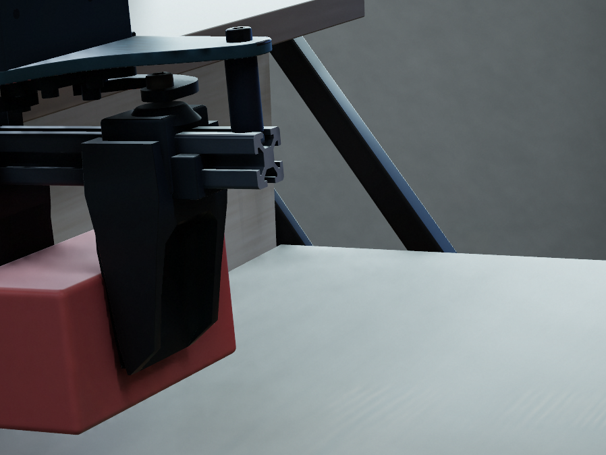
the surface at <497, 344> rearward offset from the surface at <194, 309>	17 inches.
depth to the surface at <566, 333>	36 inches.
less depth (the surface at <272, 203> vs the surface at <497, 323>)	The surface at <497, 323>.
